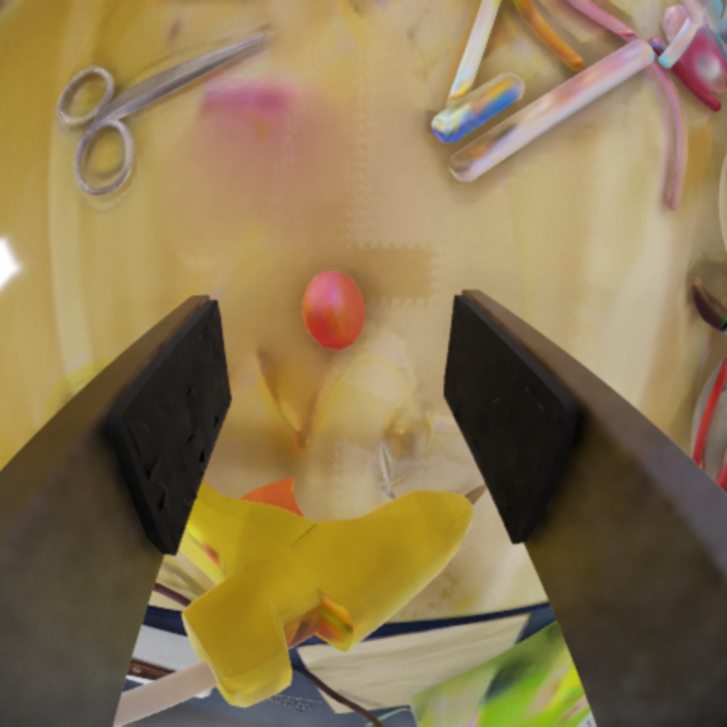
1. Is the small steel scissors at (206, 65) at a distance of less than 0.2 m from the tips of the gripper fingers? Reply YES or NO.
YES
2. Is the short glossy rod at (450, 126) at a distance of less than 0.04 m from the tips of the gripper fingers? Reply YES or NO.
NO
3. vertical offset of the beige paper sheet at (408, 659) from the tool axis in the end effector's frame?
down by 0.253 m
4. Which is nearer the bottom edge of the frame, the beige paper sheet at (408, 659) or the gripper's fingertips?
the beige paper sheet at (408, 659)
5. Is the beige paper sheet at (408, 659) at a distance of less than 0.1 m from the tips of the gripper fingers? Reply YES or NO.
NO
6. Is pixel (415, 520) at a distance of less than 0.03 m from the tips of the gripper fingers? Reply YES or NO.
NO
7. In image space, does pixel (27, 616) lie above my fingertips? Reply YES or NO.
NO
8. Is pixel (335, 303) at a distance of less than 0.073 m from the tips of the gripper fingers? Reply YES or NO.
YES
